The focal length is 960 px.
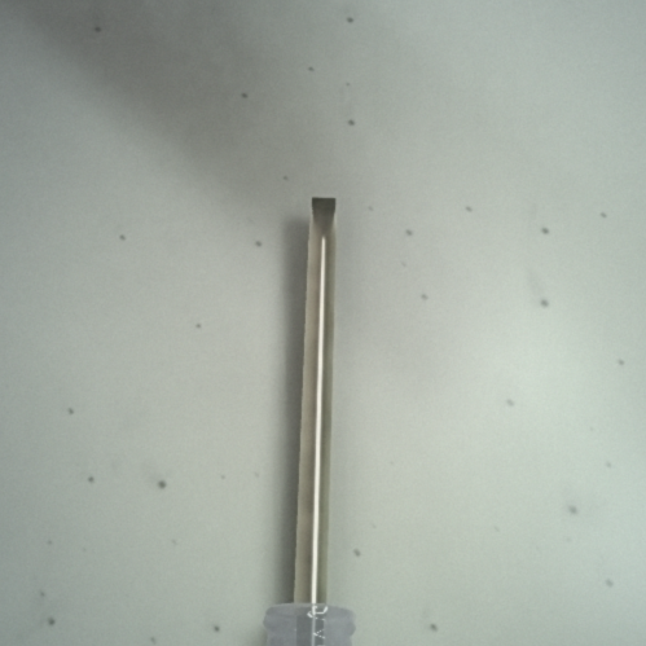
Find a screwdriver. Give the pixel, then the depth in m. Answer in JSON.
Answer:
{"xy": [295, 631], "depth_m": 0.132}

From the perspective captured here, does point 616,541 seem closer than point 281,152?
Yes

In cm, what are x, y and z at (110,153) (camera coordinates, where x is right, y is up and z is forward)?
(-4.1, 3.2, 18.3)

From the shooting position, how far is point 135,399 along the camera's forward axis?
161mm

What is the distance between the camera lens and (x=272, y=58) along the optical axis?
0.637 ft

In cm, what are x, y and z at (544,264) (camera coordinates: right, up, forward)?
(4.0, 1.0, 17.4)

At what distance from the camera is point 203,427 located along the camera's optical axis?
0.523ft

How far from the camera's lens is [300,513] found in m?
0.144

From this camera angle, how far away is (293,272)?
0.173 metres

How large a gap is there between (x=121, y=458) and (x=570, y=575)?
74 mm

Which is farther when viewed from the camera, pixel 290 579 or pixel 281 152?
pixel 281 152

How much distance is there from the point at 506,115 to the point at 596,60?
0.078ft

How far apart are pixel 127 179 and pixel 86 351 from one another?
0.036 m

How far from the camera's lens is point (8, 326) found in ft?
0.547

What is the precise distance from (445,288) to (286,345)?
3.0cm

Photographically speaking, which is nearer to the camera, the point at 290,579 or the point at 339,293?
the point at 290,579

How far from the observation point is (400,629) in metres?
0.146

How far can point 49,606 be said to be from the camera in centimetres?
14.6
